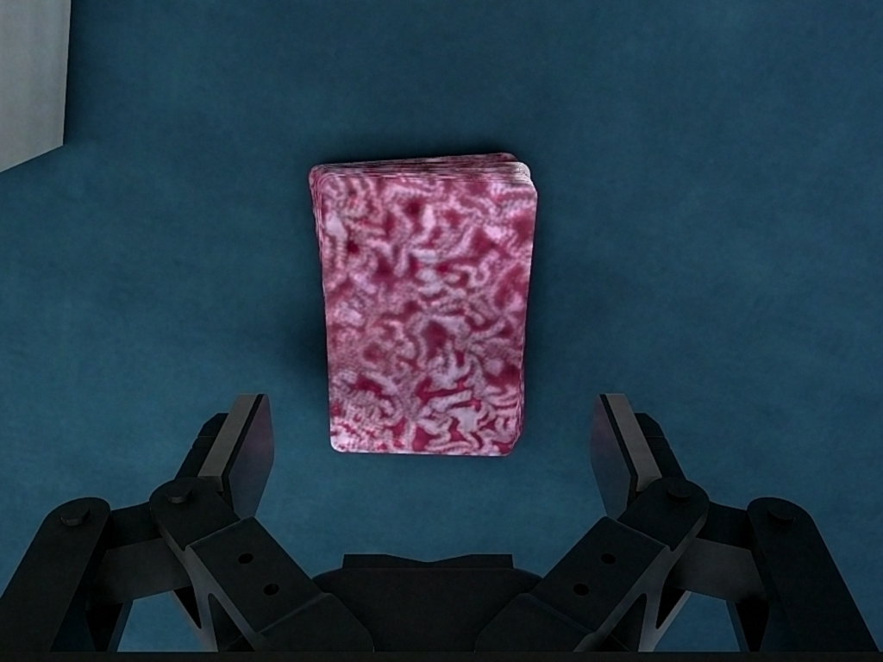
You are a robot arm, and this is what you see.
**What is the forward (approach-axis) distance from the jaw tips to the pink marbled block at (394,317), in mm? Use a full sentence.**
The along-axis distance from the fingertips to the pink marbled block at (394,317) works out to 19 mm.

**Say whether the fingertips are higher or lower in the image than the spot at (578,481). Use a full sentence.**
The fingertips are higher in the image.

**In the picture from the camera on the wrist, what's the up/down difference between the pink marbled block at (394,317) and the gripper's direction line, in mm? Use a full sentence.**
Aligning the fingers with the pink marbled block at (394,317), as seen in the wrist camera, takes a vertical move of 19 mm up.

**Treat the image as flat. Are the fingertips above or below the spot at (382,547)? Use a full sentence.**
In the image, the fingertips are above the spot at (382,547).

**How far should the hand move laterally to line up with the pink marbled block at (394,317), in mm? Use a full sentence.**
To be in line with the pink marbled block at (394,317), the fingertips should slide 11 mm left.

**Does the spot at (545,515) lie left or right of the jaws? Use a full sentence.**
Aligning the TCP with the spot at (545,515) requires a shift to the right.

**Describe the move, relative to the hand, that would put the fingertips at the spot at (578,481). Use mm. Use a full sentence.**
The fingertips will meet the spot at (578,481) after a gripper-frame move of 50 mm right, 52 mm down and 36 mm forward.

